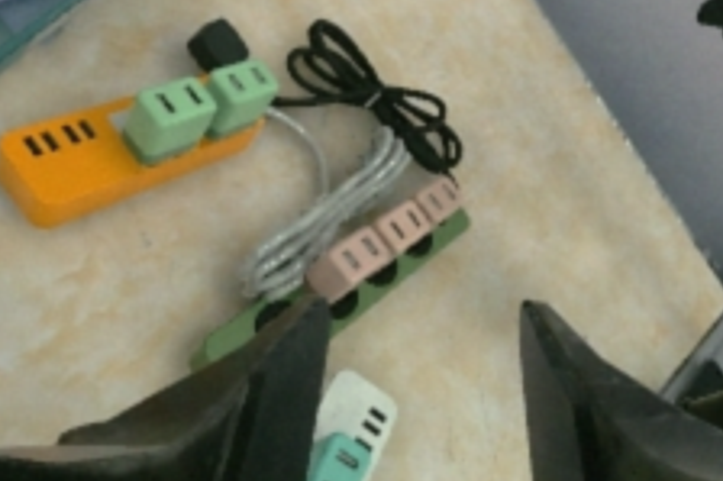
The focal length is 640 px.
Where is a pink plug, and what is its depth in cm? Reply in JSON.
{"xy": [401, 237], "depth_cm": 42.1}
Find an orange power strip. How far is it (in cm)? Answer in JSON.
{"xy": [50, 192], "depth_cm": 34.9}
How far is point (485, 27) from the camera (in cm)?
74.0
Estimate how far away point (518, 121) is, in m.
0.69
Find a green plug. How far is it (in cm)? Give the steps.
Position in the image: (175, 108)
Edges: (120, 137), (216, 101)
Size in the image = √((216 - 120)² + (137 - 101)²) = 103 px
Real size ≈ 6.0 cm
Depth = focal length · real size / size in the image = 640 · 6.0 / 103 = 37.3 cm
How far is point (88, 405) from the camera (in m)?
0.34
